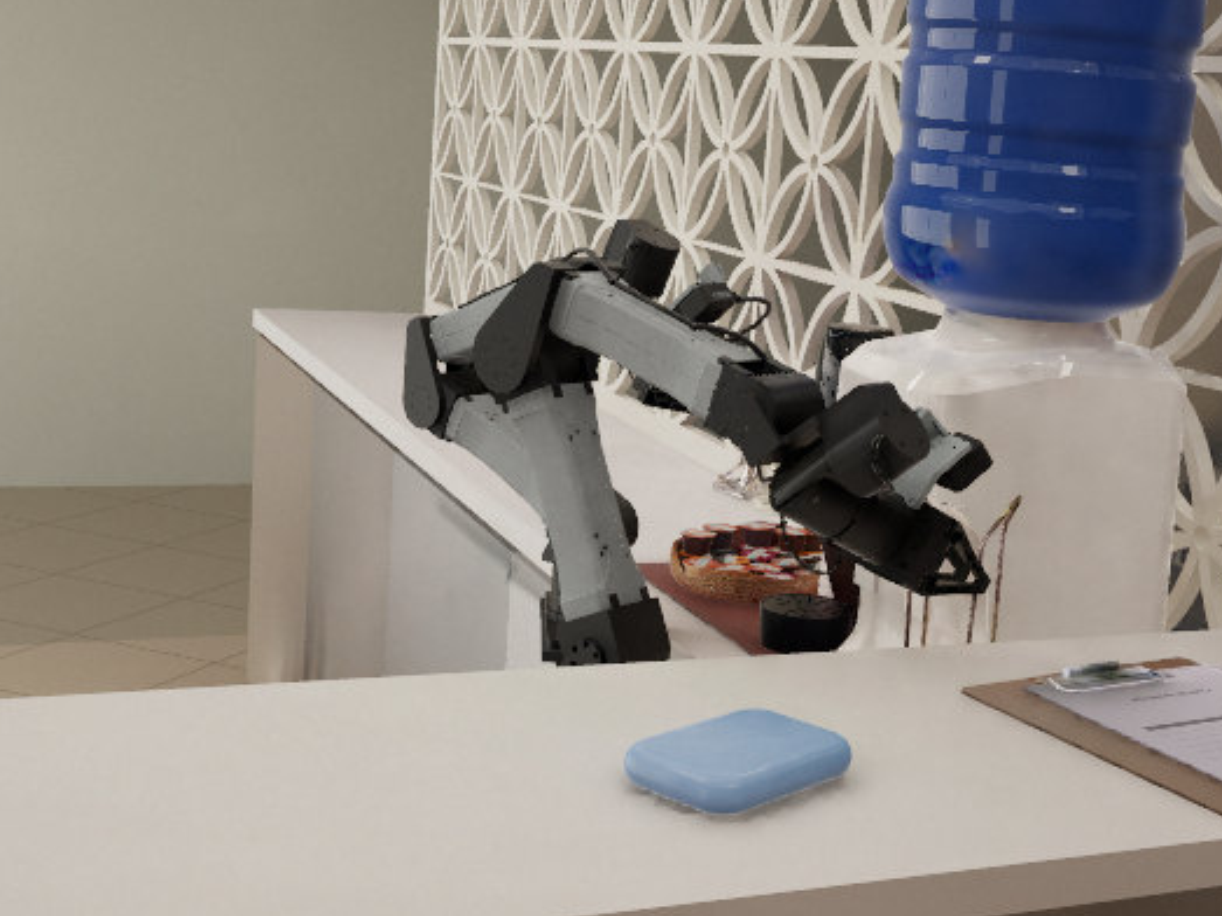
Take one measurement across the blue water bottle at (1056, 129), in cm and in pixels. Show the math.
True size ≈ 27.4 cm
Endpoints: (897, 115), (1191, 141)
Size in pixels = √((1191 − 897)² + (141 − 115)²) = 295 px
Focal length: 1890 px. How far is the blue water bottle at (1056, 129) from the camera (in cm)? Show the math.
Depth = focal length × true size ÷ size in pixels = 1890 × 27.4 ÷ 295 = 175.5 cm
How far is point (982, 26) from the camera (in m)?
1.683
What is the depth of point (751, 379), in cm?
145.2
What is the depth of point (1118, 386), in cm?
175.5
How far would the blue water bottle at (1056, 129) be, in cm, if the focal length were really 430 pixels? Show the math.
Depth = focal length × true size ÷ size in pixels = 430 × 27.4 ÷ 295 = 39.9 cm
